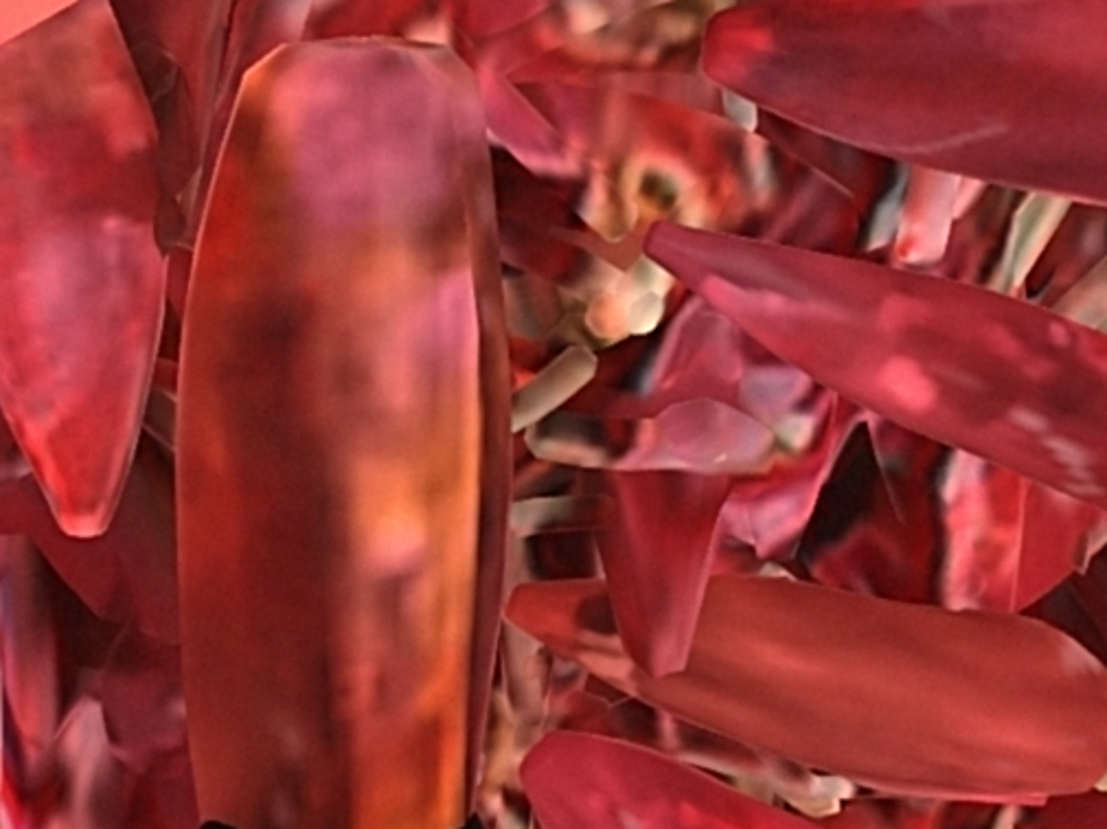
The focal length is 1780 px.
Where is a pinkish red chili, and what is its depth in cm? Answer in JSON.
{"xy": [90, 336], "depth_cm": 16.0}
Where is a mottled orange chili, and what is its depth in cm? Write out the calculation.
Pixel: (343, 654)
Opposite edges: (180, 625), (499, 625)
Apparent span = 499 - 180 = 319 px
Real span ≈ 2.2 cm
Distance = focal length · real span / apparent span = 1780 · 2.2 / 319 = 12.3 cm
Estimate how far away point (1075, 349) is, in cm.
18.2
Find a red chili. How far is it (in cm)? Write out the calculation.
Pixel: (1031, 689)
Opposite edges: (801, 763), (828, 585)
Apparent span = √((828 - 801)² + (763 - 585)²) = 180 px
Real span ≈ 2.0 cm
Distance = focal length · real span / apparent span = 1780 · 2.0 / 180 = 19.8 cm
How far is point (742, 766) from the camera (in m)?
0.217
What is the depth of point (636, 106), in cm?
17.6
